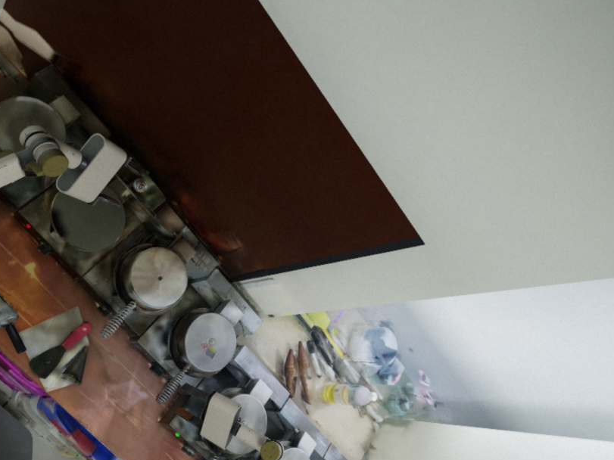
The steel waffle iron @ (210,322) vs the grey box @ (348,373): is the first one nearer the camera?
yes

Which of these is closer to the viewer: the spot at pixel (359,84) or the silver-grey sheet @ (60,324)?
the spot at pixel (359,84)

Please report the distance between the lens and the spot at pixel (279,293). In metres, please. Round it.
1.7 m

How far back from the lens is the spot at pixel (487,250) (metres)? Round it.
1.1 m

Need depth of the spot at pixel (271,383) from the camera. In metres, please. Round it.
1.7 m

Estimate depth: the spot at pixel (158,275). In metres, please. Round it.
1.5 m

